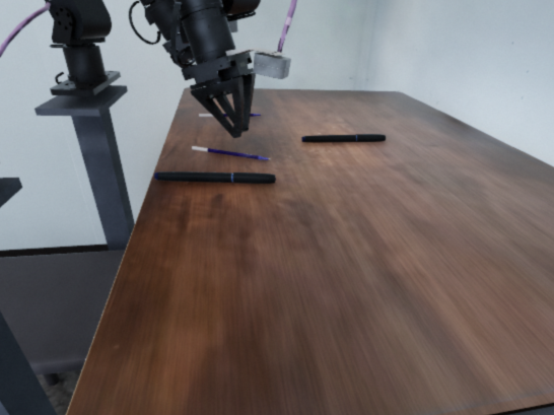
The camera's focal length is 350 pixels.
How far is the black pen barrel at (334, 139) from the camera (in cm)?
60.6
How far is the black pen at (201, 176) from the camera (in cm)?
42.7
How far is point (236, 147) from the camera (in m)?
0.55
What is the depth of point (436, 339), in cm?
24.7
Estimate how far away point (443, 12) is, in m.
0.81
